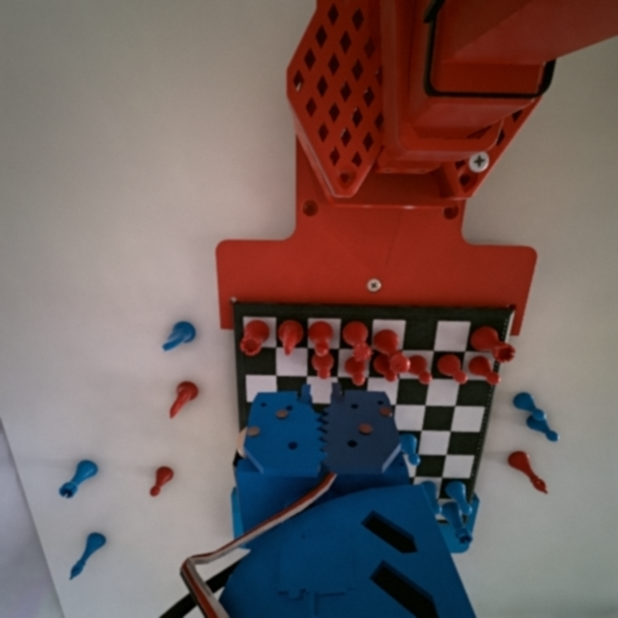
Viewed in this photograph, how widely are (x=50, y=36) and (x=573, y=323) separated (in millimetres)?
380

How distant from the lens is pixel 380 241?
198 mm

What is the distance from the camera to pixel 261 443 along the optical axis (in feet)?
0.357

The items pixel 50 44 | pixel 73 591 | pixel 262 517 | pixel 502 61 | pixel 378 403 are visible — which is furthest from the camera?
pixel 73 591

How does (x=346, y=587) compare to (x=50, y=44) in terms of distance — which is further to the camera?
(x=50, y=44)

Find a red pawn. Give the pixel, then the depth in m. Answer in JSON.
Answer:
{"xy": [166, 474], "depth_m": 0.258}

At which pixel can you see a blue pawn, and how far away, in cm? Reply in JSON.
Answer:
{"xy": [406, 445], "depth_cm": 22.4}

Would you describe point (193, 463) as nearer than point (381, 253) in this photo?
No

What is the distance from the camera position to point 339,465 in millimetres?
99

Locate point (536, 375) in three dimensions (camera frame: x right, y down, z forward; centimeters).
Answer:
(17.4, 5.1, 23.5)

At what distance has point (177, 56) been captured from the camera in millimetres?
178

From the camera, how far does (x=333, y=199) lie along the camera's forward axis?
159 millimetres

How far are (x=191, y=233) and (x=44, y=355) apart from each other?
0.151 m

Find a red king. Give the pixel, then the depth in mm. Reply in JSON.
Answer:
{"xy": [380, 339], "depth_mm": 202}

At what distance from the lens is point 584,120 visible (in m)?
0.186

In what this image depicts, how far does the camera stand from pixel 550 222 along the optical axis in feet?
0.666

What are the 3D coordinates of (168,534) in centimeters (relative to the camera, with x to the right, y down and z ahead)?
(-13.0, 20.9, 28.5)

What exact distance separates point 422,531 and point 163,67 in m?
0.251

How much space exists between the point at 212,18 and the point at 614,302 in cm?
31.7

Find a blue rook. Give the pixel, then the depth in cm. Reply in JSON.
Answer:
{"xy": [85, 470], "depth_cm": 25.5}

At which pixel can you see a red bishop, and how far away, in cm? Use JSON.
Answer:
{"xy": [519, 461], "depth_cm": 25.0}

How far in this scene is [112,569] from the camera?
0.298m
